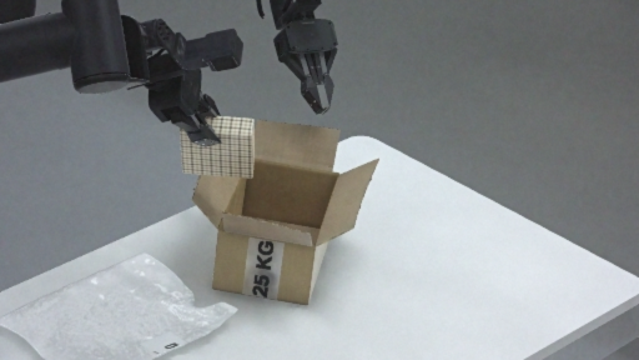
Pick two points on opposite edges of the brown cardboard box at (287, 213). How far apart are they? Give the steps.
Actual size ≈ 22.7 cm
Opposite edges: (197, 180), (341, 233)
Apparent size = √((341 − 197)² + (233 − 180)²) = 153 px
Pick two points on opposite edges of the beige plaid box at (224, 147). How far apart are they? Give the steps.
Actual size ≈ 10.3 cm
Opposite edges: (181, 147), (254, 147)
Apparent size = 254 − 181 = 73 px
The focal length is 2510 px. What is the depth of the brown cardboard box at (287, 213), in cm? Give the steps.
Distance = focal length × actual size ÷ apparent size = 2510 × 22.7 ÷ 153 = 372.4 cm
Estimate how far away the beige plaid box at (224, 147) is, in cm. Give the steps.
Distance = focal length × actual size ÷ apparent size = 2510 × 10.3 ÷ 73 = 354.2 cm
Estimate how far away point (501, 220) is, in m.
3.914
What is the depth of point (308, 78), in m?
3.774
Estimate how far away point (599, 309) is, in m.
3.718
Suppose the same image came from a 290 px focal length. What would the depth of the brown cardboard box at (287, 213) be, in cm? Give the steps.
Distance = focal length × actual size ÷ apparent size = 290 × 22.7 ÷ 153 = 43.0 cm
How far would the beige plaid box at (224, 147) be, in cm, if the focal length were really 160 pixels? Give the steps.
Distance = focal length × actual size ÷ apparent size = 160 × 10.3 ÷ 73 = 22.6 cm
